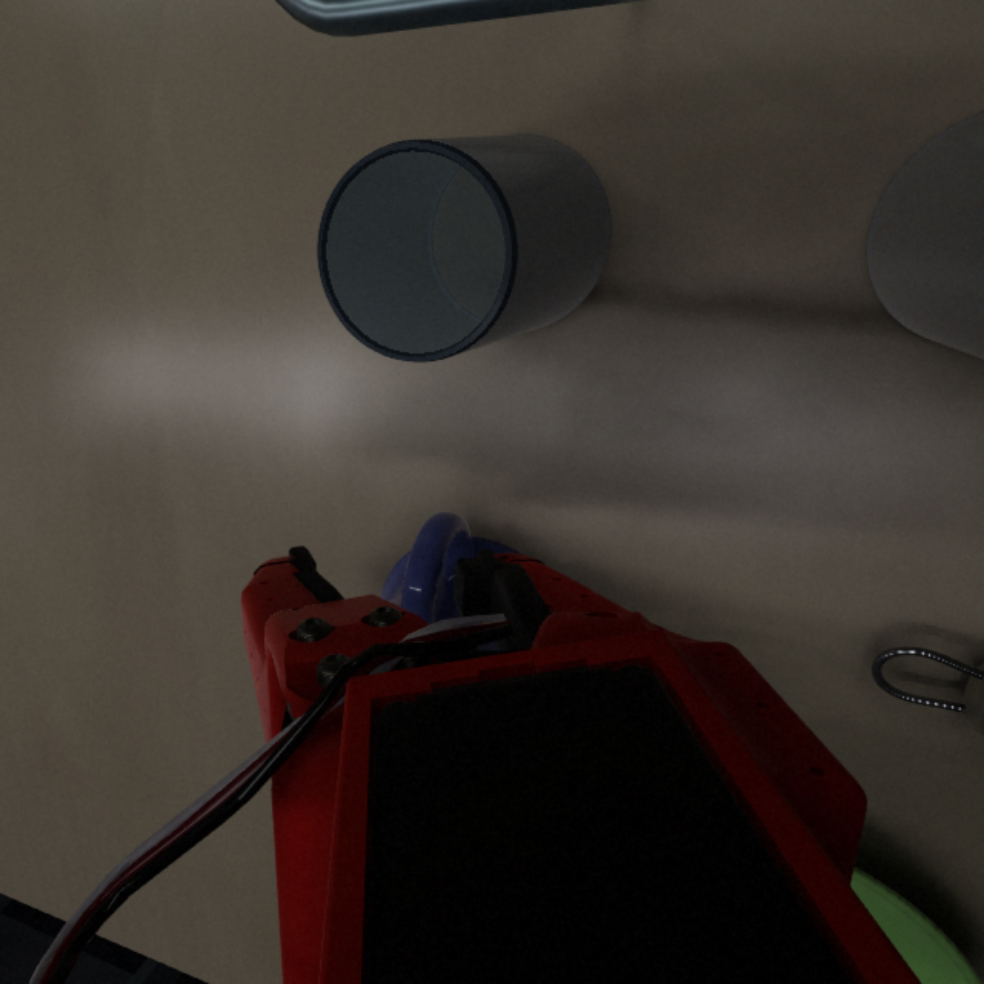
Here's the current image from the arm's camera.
Q1. What forward advance puts the fingertips level with point (65, 820)?
A1. 12.8 cm more.

Q2. What is the projected distance from the fingertips to point (163, 223) along the approach direction?
A2. Point (163, 223): 6.8 cm.

Q3. does the gripper need to shift left to line up with point (163, 223)
A3. yes

Q4. by how far is point (282, 380) above or below the gripper axis in the wrist cam image
A4. Roughly 3.5 cm up.

Q5. Looking down the gripper's axis, how far ahead of the tips is point (282, 380)?
A5. About 5.6 cm, forward only.

Q6. left or right for point (65, 820)
A6. Left for point (65, 820).

Q7. What's the horizontal offset of point (282, 380) from the tool tip in this view?
A7. For point (282, 380): 3.2 cm left.

